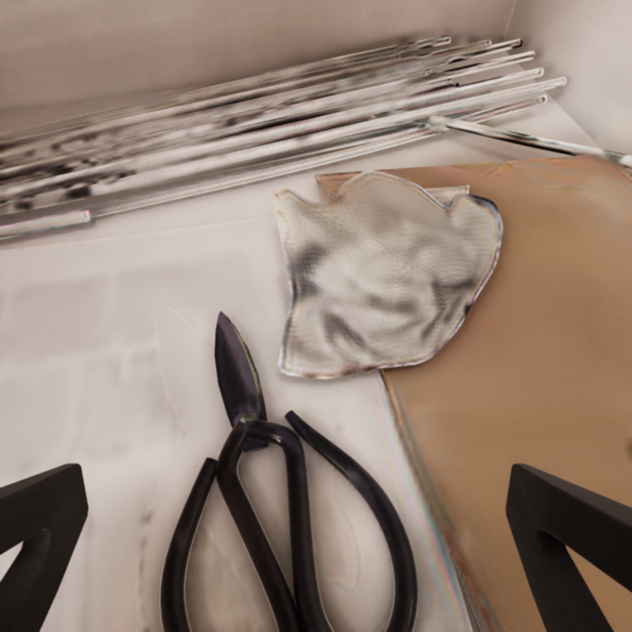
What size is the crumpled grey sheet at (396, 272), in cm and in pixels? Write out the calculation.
Actual size ≈ 9.9 cm
Endpoints: (288, 276), (493, 269)
Size in pixels = √((493 − 288)² + (276 − 269)²) = 205 px
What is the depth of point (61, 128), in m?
0.313
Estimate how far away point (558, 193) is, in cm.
26.9
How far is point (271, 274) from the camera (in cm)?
25.6
